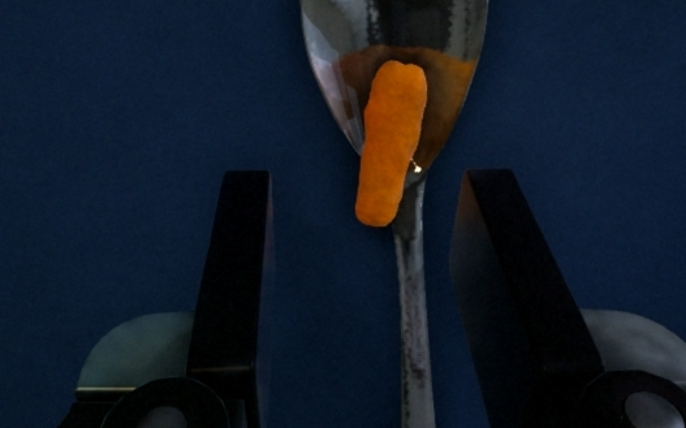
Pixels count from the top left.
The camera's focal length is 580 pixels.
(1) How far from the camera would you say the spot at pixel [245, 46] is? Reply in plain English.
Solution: 11.3 centimetres.
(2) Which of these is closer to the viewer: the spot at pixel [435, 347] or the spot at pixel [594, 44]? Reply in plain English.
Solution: That would be the spot at pixel [594, 44].
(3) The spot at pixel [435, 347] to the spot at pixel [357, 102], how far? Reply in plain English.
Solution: About 6.2 centimetres.
